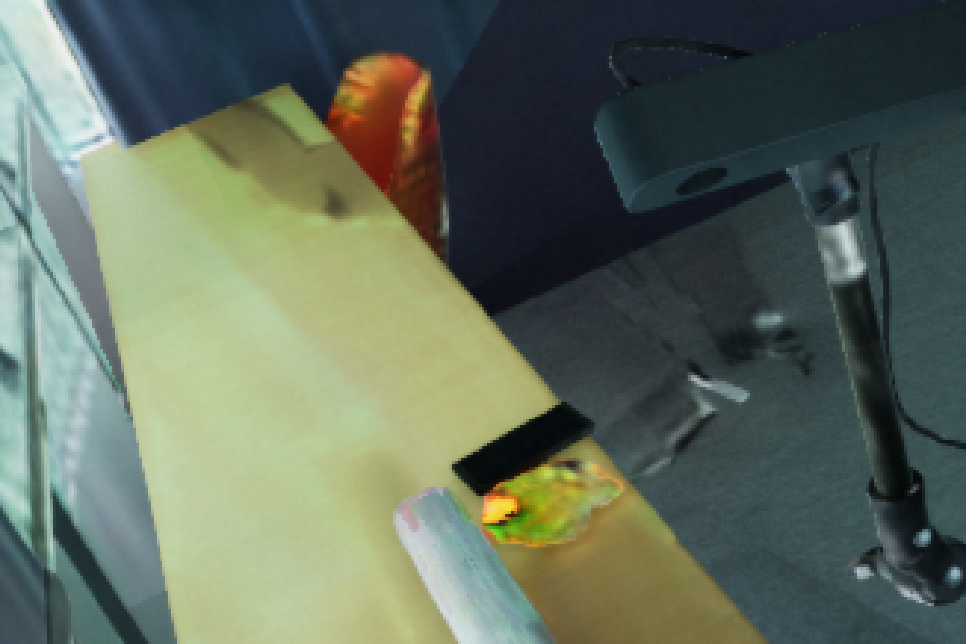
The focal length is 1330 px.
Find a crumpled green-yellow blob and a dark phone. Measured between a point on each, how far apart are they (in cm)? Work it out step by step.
Crumpled green-yellow blob: pixel (571, 483), depth ≈ 129.1 cm
Dark phone: pixel (527, 447), depth ≈ 139.0 cm
Gap in the image plane ≈ 5.7 cm
Depth gap = 139.0 - 129.1 = 9.9 cm
Distance = sqrt(gap in the image plane^2 + depth gap^2) = sqrt(5.7^2 + 9.9^2) = 11.4 cm
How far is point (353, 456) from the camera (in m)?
1.495
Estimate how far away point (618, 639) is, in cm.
112.6
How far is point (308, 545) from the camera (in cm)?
137.5
